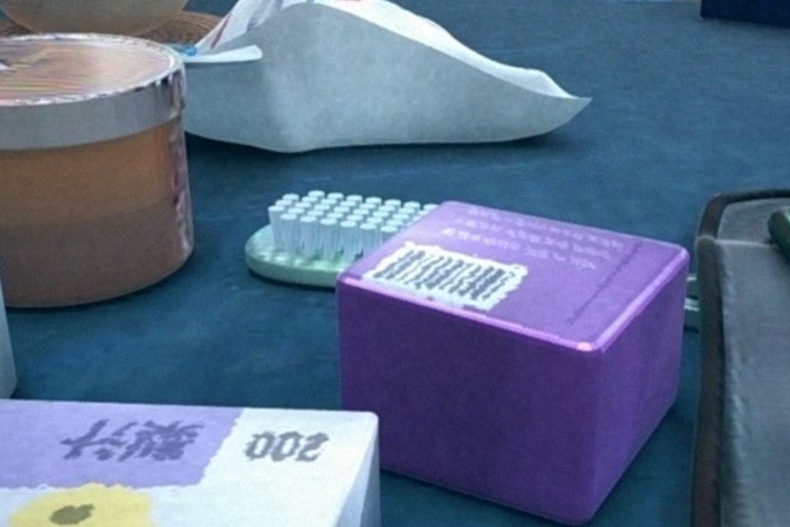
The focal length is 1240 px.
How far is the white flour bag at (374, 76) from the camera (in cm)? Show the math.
Actual span: about 16.4 cm
Edges: (196, 43), (574, 115)
Apparent span = sqrt((574 - 196)^2 + (115 - 43)^2) = 385 px
Depth = focal length * actual span / apparent span = 1240 * 16.4 / 385 = 52.8 cm
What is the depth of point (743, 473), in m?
0.290
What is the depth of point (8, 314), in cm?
37.1
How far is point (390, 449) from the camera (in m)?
0.292
